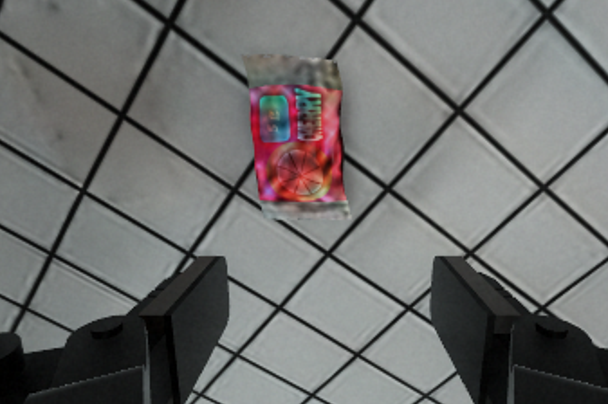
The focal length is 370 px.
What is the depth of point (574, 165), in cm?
13.9
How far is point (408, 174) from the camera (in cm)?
14.2
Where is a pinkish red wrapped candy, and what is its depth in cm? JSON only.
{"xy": [304, 166], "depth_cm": 13.3}
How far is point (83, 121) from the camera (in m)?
0.14
